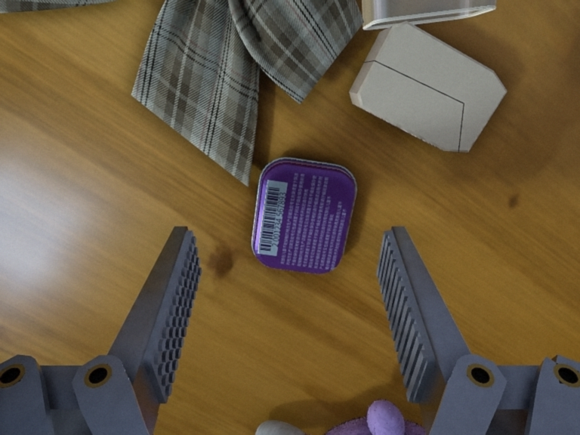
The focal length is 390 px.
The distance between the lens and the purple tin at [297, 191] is 18.4 cm.
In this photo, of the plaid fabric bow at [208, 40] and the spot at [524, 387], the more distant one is the plaid fabric bow at [208, 40].
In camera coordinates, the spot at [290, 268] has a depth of 19.8 cm.
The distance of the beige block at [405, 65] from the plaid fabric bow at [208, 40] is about 8.2 cm.
